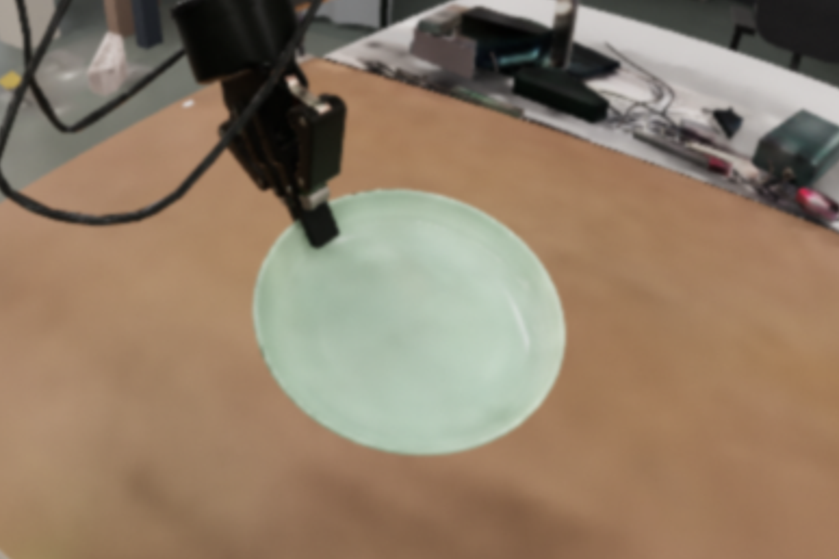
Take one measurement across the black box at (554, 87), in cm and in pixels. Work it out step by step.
Actual size ≈ 18.6 cm
Edge pixels: (517, 73), (609, 108)
Size in pixels = sqrt((609 - 517)^2 + (108 - 73)^2) = 98 px
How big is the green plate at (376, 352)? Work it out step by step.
Actual size ≈ 19.4 cm
Edge pixels: (253, 321), (563, 321)
Size in pixels = 563 - 253 = 310 px
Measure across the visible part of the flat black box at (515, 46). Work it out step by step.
Actual size ≈ 18.6 cm
Edge pixels: (461, 32), (550, 56)
Size in pixels = sqrt((550 - 461)^2 + (56 - 32)^2) = 92 px
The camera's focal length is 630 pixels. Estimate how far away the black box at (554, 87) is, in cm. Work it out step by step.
Distance from the camera = focal length * actual size / size in pixels = 630 * 18.6 / 98 = 119.6 cm
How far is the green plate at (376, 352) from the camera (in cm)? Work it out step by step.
Distance from the camera = focal length * actual size / size in pixels = 630 * 19.4 / 310 = 39.4 cm
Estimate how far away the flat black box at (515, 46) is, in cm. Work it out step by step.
Distance from the camera = focal length * actual size / size in pixels = 630 * 18.6 / 92 = 127.4 cm
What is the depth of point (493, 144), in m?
1.000
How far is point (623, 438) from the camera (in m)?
0.573
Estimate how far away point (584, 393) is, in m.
0.617
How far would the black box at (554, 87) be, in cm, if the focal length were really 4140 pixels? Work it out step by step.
Distance from the camera = focal length * actual size / size in pixels = 4140 * 18.6 / 98 = 785.8 cm
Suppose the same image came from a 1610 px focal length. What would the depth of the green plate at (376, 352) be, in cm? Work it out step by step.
Distance from the camera = focal length * actual size / size in pixels = 1610 * 19.4 / 310 = 100.8 cm
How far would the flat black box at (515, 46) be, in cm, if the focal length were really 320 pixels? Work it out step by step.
Distance from the camera = focal length * actual size / size in pixels = 320 * 18.6 / 92 = 64.7 cm
